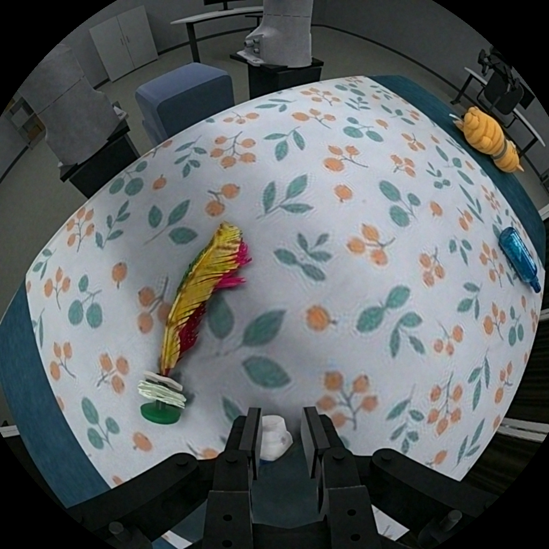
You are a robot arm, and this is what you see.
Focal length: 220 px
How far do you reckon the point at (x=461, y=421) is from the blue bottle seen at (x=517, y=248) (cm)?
28.6 cm
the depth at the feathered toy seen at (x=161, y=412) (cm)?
14.4 cm
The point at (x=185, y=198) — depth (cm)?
23.4 cm
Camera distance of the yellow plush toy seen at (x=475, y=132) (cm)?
26.4 cm
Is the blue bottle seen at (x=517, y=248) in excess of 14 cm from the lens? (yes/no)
Yes
